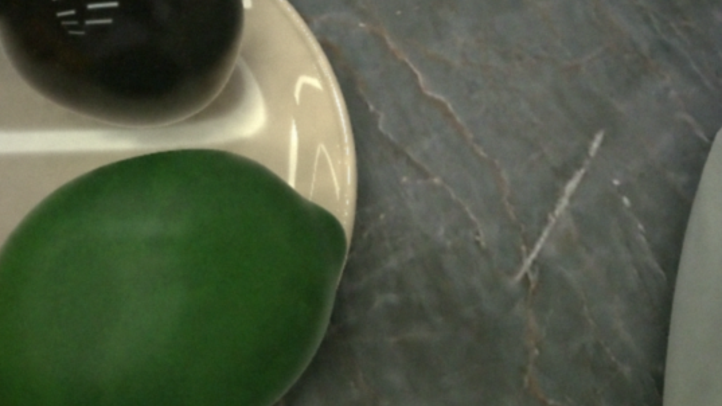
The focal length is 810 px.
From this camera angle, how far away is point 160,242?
0.15 metres

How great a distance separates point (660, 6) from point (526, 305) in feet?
0.46

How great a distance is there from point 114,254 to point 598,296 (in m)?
0.15

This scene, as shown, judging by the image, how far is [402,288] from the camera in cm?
23.1

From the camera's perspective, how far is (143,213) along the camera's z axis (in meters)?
0.15

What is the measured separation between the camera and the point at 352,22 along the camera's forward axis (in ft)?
0.91

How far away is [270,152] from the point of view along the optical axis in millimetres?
238

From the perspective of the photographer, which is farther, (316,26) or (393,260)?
(316,26)

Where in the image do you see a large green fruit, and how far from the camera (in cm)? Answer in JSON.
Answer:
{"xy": [178, 326], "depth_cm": 14.9}

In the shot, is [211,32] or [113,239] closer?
[113,239]

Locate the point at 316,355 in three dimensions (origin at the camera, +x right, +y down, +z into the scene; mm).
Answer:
(-12, 41, 218)

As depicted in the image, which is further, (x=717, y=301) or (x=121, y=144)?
(x=121, y=144)

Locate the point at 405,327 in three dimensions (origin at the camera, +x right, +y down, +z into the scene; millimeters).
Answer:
(12, 35, 225)

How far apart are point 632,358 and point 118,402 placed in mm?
147

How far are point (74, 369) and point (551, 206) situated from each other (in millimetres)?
155

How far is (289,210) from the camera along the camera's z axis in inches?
6.43

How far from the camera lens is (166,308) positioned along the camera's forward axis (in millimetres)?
148

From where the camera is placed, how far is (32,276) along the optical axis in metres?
0.15
